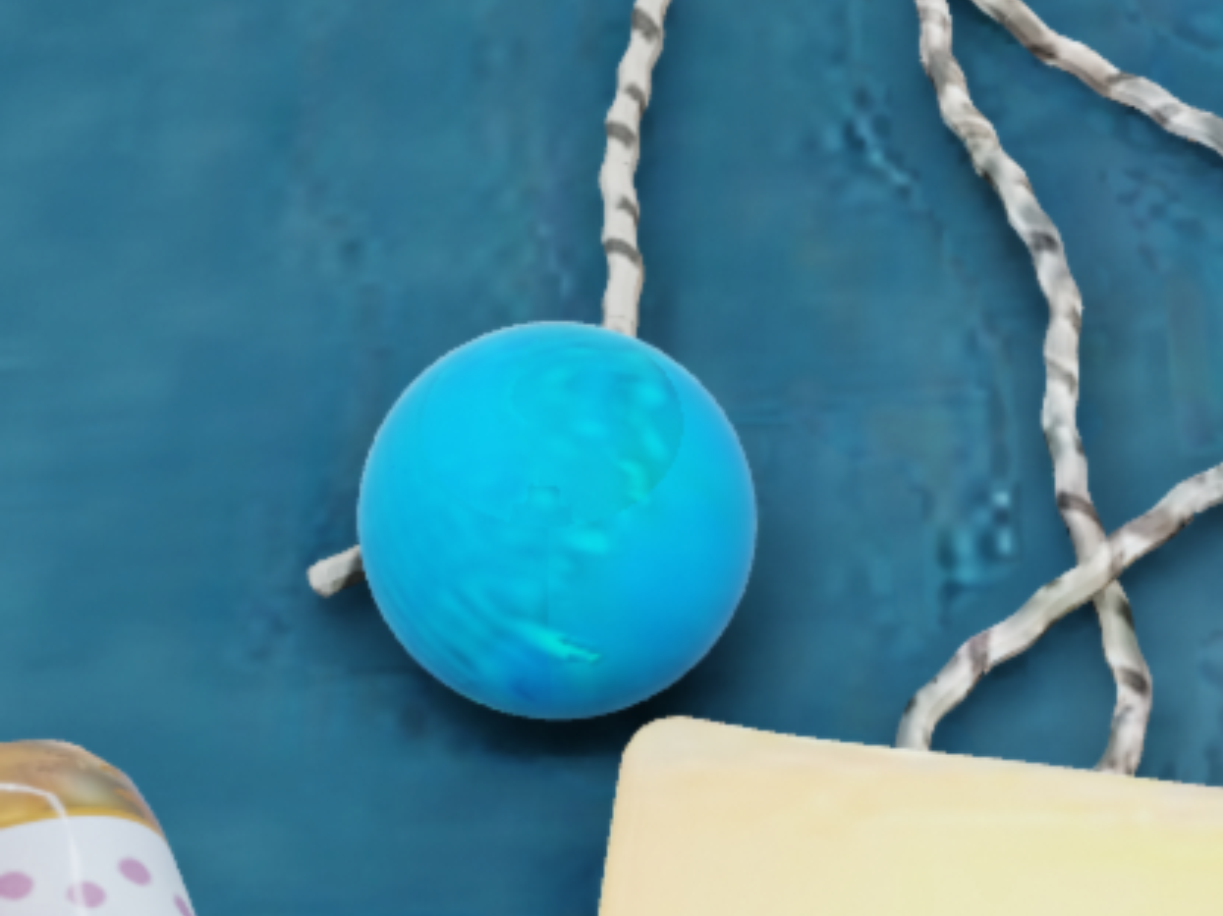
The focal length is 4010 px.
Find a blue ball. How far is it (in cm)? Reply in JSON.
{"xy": [596, 531], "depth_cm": 47.6}
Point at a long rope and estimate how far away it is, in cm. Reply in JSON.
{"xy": [1094, 569], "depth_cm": 51.8}
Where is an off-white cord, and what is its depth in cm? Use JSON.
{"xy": [623, 166], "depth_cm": 55.4}
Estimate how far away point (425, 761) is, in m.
0.507
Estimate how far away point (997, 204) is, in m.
0.565
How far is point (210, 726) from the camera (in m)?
0.509
